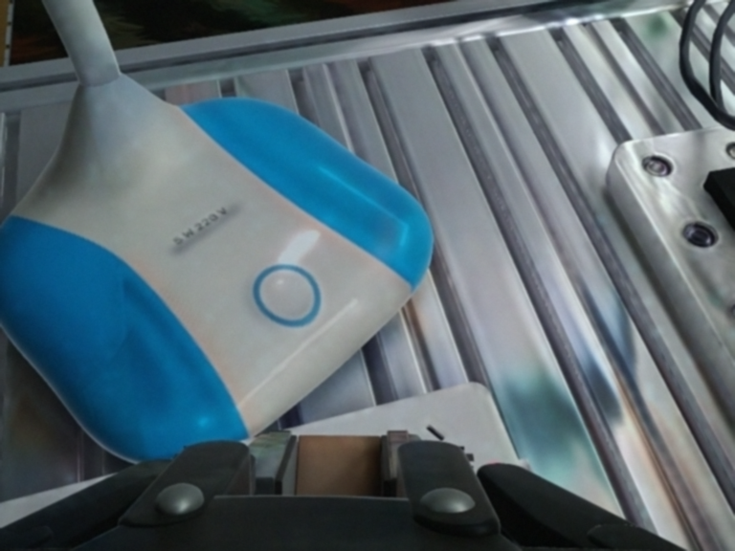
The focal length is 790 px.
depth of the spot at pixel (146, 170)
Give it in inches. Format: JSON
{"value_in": 13.1}
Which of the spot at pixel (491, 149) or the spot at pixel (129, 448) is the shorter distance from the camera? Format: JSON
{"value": "spot at pixel (129, 448)"}
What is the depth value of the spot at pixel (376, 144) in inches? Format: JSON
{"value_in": 16.6}
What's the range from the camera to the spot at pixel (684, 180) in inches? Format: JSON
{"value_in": 15.0}
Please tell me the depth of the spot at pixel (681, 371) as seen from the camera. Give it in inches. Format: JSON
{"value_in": 13.2}
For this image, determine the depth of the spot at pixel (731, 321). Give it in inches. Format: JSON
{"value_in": 13.1}
